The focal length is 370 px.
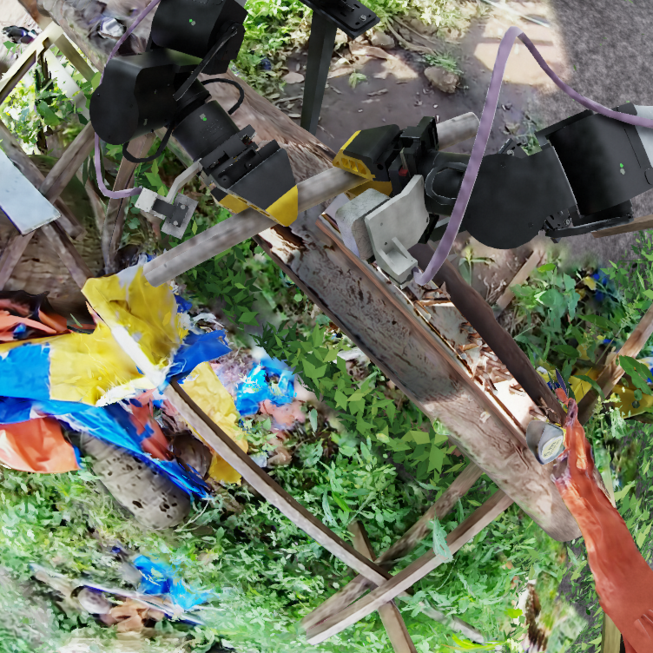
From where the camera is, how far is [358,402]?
122.2 centimetres

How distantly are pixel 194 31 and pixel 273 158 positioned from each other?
142 mm

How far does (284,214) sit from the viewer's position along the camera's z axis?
317 millimetres

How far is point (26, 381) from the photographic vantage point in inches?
31.68

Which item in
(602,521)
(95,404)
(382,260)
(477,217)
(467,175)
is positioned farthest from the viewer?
(95,404)

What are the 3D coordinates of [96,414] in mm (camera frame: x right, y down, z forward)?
(-770, 316, 1066)

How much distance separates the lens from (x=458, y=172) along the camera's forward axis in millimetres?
262

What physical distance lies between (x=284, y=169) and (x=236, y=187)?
4.5cm

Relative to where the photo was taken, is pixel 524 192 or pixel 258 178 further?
pixel 258 178

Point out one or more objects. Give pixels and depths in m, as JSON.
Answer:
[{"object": "long grey pipe", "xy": [250, 219], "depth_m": 0.333}]

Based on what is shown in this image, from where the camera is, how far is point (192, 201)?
328 mm

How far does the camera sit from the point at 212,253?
34.2 cm

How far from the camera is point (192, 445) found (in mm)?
1345

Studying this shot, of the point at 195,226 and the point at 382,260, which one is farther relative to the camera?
the point at 195,226

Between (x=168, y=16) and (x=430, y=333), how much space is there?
52.8cm

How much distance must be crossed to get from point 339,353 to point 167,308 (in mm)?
686

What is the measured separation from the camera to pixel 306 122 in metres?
1.088

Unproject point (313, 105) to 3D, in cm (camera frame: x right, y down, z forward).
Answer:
(-3.3, -64.6, 95.1)
